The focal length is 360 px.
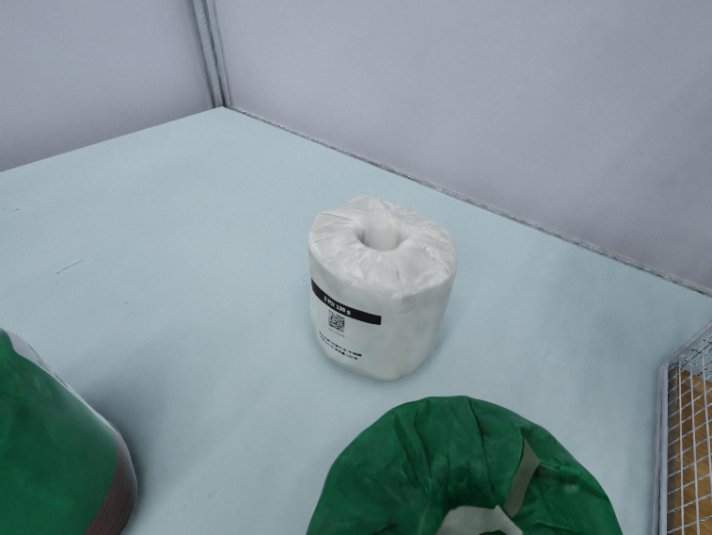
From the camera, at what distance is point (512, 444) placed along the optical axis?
0.446ft

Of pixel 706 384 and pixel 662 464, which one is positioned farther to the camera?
pixel 706 384

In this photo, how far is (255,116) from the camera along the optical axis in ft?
2.399

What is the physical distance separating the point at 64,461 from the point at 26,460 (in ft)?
0.071

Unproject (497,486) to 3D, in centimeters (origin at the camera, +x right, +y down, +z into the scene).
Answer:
(5.3, 8.1, 12.8)

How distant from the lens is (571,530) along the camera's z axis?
12.2 cm

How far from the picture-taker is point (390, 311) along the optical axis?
0.230 metres

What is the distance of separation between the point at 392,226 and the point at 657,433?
26.3 cm

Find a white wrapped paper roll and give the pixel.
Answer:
(413, 258)

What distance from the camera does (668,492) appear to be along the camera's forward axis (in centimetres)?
23.1

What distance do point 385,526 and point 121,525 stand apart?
0.181 meters

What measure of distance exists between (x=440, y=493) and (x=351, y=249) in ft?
0.484

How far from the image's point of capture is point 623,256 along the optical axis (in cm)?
45.6

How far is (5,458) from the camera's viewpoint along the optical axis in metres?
0.143

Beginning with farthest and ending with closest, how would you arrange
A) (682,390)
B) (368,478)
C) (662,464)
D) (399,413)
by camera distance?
(682,390), (662,464), (399,413), (368,478)

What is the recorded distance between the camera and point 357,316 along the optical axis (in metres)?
0.245

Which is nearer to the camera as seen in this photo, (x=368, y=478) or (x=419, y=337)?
(x=368, y=478)

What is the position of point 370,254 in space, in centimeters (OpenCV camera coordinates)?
(1.1, -0.8, 23.7)
